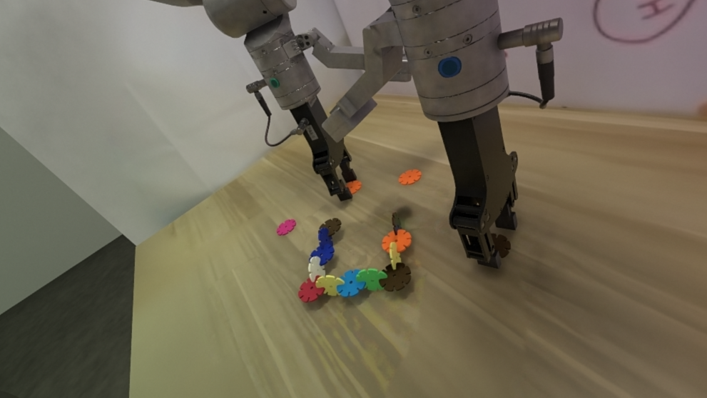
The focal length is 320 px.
1. Estimate the distance between the camera and the blue snowflake block near (x=348, y=286).
roughly 323 mm
2. Estimate the distance between the camera and the red snowflake block near (x=304, y=288).
roughly 346 mm
3. Estimate the distance between the camera and the orange snowflake block near (x=404, y=235).
roughly 346 mm
4. Estimate the distance between the camera and point (x=407, y=67).
roughly 345 mm
5. Estimate the distance between the camera and point (x=478, y=224).
roughly 236 mm
6. Estimate the distance between the camera and the dark brown snowflake block near (x=399, y=286).
roughly 298 mm
